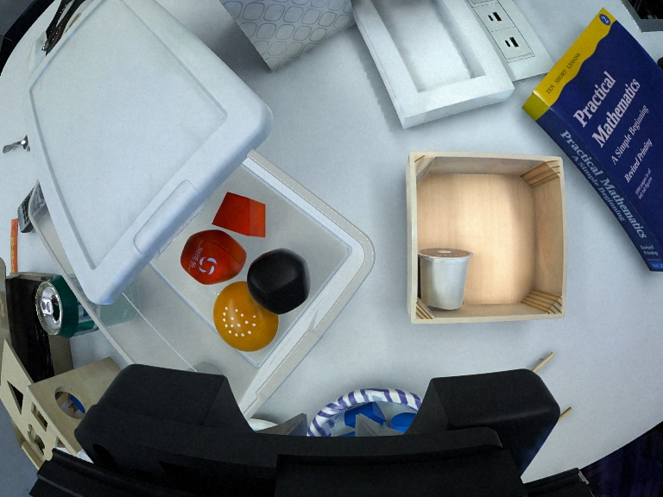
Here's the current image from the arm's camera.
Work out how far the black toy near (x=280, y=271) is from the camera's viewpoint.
27.1 centimetres
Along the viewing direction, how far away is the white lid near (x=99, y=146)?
22.3 centimetres
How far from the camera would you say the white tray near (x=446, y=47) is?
28.5 centimetres
